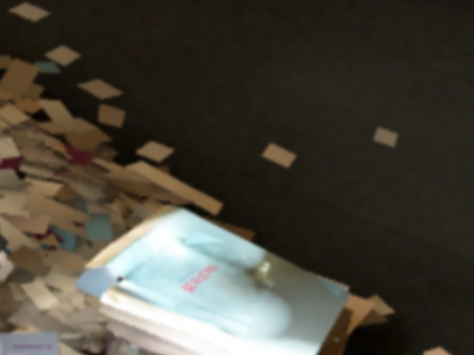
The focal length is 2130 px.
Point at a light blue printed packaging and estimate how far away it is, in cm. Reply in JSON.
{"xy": [222, 291], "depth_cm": 421.0}
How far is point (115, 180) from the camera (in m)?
4.86
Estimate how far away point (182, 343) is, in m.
4.07
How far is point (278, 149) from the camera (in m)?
5.18
